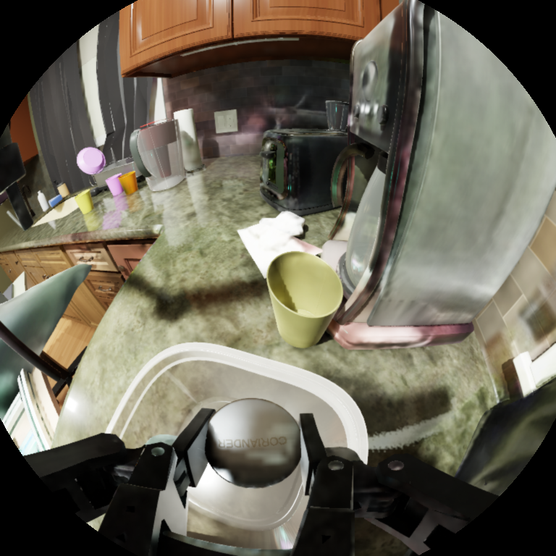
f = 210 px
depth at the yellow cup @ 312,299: 27.2 cm
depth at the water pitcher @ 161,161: 58.1 cm
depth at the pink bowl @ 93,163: 70.8 cm
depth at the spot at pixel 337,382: 21.5 cm
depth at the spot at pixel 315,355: 24.2 cm
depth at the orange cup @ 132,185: 68.0 cm
